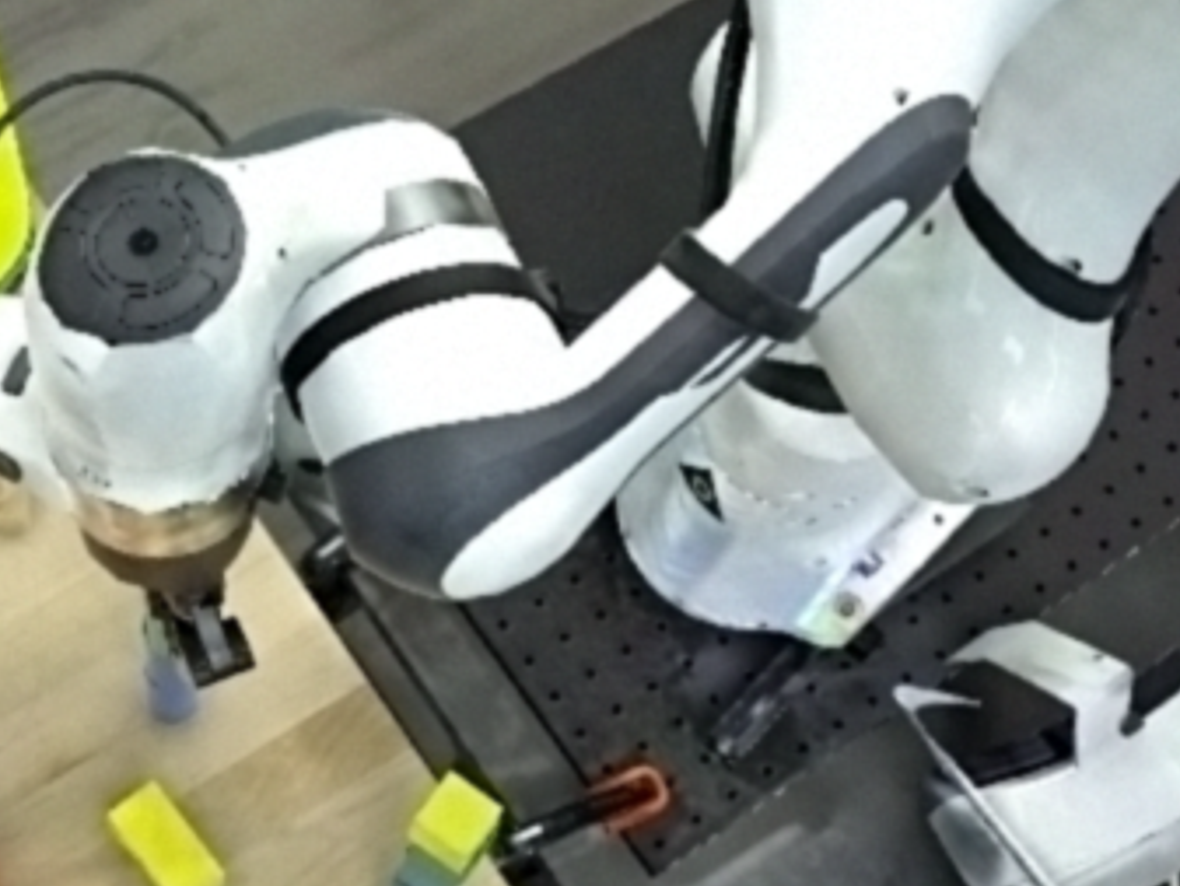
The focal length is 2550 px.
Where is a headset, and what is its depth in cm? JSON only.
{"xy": [1073, 856], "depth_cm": 135.6}
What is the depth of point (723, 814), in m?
1.424
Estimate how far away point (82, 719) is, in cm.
132.1
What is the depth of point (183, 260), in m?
0.844
